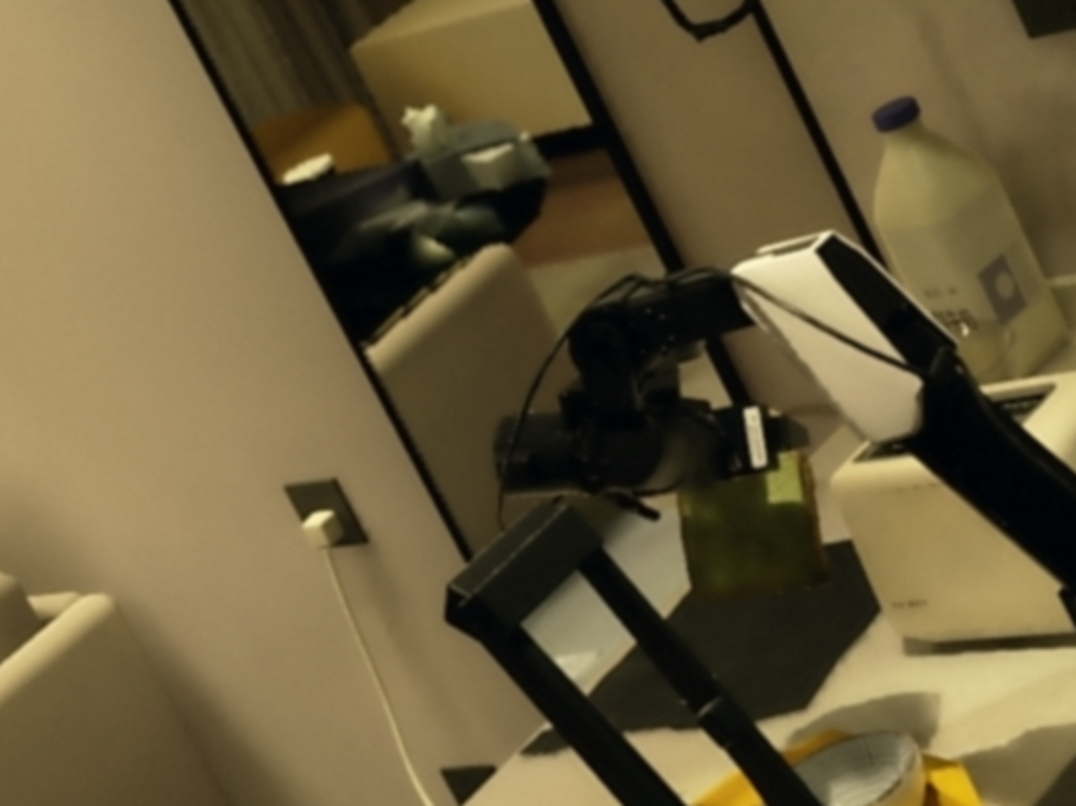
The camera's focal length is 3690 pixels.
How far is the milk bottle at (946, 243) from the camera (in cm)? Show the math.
Real size ~ 11.2 cm
Opposite edges: (897, 267), (1013, 212)
Size in the image = sqrt((1013 - 897)**2 + (267 - 212)**2) = 128 px
Depth = focal length * real size / size in the image = 3690 * 11.2 / 128 = 322.9 cm
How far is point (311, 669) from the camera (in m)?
4.343
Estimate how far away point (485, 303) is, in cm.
380.0
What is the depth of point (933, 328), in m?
2.380
